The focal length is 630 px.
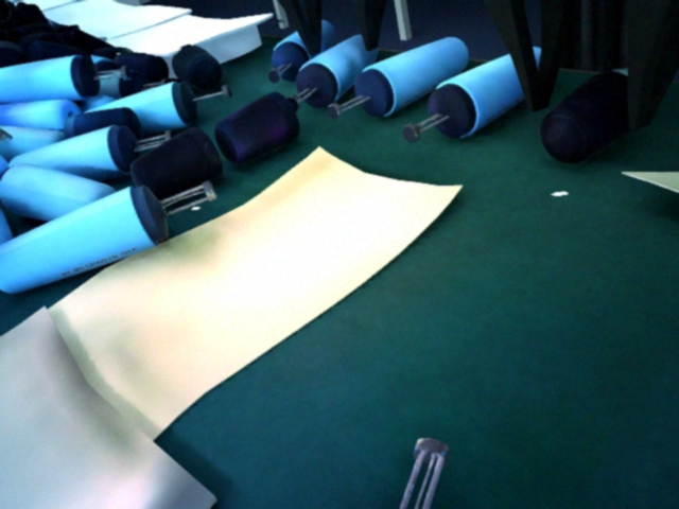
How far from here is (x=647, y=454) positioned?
19.3 centimetres

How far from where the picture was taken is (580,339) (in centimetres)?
23.7

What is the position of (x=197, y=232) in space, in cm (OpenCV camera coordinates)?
(-8.1, -1.3, 36.5)

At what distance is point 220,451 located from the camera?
23.1cm

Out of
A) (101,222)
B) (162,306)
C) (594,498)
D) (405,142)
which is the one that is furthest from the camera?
(405,142)

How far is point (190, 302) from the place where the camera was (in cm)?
30.9

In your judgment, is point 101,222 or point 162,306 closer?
point 162,306

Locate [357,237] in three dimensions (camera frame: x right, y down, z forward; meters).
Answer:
(0.009, -0.009, 0.323)

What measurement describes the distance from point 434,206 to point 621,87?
0.115 metres

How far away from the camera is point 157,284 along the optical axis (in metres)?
0.329

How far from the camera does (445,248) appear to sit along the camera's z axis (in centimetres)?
30.3

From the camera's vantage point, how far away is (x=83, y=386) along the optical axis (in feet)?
0.881

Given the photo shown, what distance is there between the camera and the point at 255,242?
342 mm

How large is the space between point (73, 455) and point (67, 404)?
3.0 cm

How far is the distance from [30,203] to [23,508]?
0.235 m

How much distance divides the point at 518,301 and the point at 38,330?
227 millimetres

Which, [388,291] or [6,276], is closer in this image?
[388,291]
